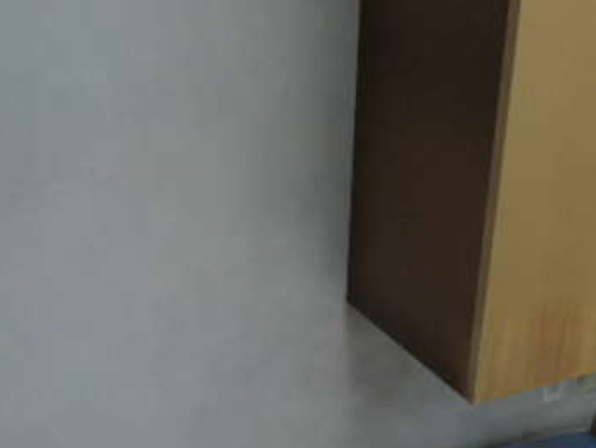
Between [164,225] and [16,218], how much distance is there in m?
0.177

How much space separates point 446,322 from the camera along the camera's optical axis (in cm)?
85.0

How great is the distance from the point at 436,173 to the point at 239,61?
1.009 ft

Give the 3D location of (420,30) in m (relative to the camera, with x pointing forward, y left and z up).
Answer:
(0.848, -0.154, 0.239)

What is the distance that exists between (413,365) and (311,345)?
0.712 ft

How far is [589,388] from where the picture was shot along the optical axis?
4.694ft

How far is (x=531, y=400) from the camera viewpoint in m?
1.370

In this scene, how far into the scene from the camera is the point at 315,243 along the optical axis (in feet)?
3.505

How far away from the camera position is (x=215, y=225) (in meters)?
0.999

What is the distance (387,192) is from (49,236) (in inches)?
17.31

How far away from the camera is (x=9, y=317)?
93.1 cm

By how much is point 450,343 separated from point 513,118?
29.8cm

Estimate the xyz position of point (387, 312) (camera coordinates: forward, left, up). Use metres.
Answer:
(0.992, -0.133, -0.128)

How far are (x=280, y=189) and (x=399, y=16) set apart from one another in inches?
11.71

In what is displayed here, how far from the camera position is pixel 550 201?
764 mm

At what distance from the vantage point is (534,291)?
2.607ft

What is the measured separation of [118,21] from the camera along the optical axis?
2.885ft

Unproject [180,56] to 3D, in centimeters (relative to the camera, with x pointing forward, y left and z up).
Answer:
(91.7, 14.4, 21.2)
